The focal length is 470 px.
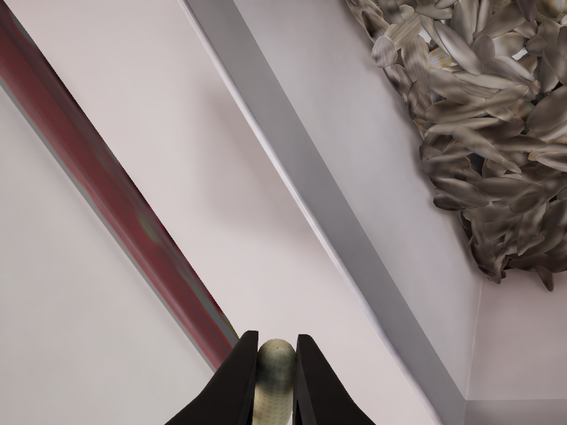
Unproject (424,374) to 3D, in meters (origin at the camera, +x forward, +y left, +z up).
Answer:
(0.133, -0.040, -0.046)

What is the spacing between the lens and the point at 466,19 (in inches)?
5.83

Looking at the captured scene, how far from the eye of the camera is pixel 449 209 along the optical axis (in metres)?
0.174

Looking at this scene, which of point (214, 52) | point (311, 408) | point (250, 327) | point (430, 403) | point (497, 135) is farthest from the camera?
point (250, 327)

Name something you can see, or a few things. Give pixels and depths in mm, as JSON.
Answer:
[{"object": "sunflower seed", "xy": [558, 159], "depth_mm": 153}]

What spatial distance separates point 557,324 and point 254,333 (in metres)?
0.108

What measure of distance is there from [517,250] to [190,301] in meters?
0.223

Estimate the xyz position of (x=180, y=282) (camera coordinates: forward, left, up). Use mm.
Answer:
(325, 71, -48)

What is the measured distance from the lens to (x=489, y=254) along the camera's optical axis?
0.178 meters

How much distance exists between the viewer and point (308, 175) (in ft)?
0.386

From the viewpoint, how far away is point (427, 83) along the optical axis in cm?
16.1

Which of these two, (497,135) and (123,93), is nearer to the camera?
(497,135)

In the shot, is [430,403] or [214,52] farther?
[430,403]

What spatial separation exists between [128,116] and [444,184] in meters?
0.186

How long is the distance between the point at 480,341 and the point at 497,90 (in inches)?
3.40

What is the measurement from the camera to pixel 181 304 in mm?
321

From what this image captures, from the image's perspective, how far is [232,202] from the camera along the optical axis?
0.896ft

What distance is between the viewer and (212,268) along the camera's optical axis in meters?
0.309
